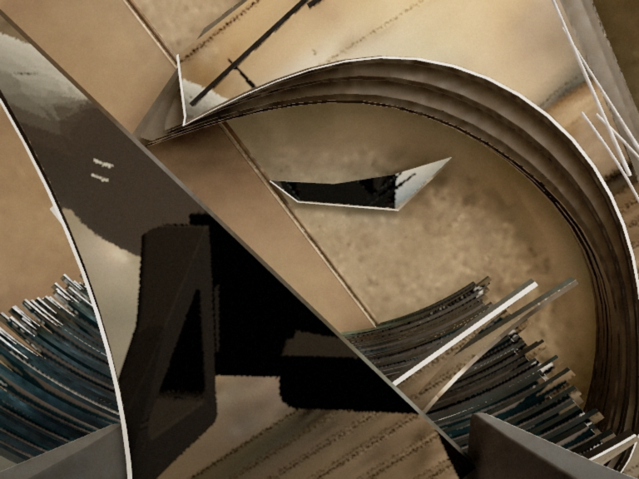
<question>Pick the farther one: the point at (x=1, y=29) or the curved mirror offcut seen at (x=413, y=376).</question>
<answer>The curved mirror offcut seen at (x=413, y=376)</answer>
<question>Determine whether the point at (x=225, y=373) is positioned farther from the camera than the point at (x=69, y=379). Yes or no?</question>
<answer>No</answer>
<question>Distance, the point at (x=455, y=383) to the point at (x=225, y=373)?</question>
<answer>0.131 metres</answer>
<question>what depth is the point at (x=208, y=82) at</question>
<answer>0.213 metres</answer>
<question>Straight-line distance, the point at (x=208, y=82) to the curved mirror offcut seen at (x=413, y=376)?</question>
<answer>0.158 metres</answer>
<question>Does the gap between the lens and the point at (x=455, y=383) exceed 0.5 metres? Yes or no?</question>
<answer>No</answer>
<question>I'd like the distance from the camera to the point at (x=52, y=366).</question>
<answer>0.184 metres</answer>
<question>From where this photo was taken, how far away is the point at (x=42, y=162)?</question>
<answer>0.079 metres</answer>
